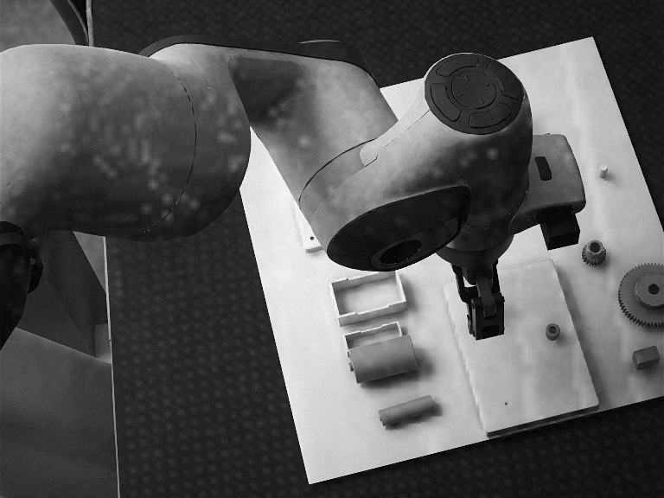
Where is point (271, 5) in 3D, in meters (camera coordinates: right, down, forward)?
(-0.063, -0.255, 1.641)

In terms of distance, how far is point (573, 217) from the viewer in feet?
4.066

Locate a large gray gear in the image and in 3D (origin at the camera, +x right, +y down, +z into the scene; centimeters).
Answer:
(629, 288), at (27.7, 3.7, 146.0)

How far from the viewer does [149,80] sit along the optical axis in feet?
2.924

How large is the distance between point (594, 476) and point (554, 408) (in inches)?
2.75

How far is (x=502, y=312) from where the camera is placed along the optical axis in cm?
128.9

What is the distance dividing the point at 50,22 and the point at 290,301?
126.4 cm

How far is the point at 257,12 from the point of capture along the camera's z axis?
1.639m

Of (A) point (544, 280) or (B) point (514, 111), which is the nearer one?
(B) point (514, 111)

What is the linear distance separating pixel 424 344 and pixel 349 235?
378mm

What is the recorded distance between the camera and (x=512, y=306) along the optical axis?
1.458 m

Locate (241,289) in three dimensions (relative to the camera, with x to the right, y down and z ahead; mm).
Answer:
(-87, 39, 1509)

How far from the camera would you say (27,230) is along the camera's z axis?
0.866m

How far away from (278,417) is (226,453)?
0.059 meters

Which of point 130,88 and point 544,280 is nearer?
point 130,88

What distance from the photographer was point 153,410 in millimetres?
1464

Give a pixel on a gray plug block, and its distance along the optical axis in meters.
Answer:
[646,357], 1.413 meters

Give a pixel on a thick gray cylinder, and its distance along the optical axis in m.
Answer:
(390, 355), 1.427 m

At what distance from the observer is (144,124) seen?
0.875 m

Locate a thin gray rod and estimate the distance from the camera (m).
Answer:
[420, 405], 1.423 m

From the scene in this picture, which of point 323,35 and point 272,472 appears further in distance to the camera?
point 323,35
